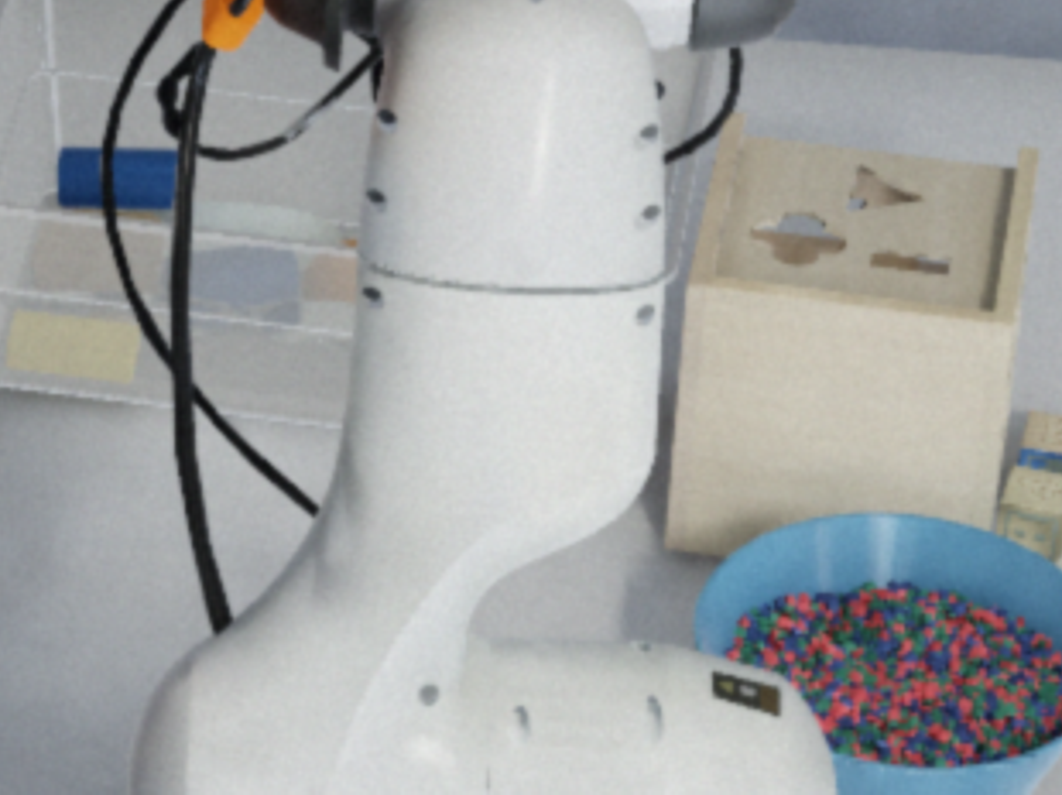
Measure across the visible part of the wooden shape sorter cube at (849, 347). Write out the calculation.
Physical size ≈ 14.2 cm
Edge pixels: (682, 328), (1013, 367)
Size in the image = sqrt((1013 - 682)^2 + (367 - 328)^2) = 333 px
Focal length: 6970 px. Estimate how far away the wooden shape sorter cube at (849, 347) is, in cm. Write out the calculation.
Depth = focal length * physical size / size in the image = 6970 * 14.2 / 333 = 297.2 cm
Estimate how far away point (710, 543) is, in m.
3.063
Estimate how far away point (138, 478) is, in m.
3.107
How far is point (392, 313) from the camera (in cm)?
247.5
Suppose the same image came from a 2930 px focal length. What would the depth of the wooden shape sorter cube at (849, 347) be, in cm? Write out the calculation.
Depth = focal length * physical size / size in the image = 2930 * 14.2 / 333 = 124.9 cm
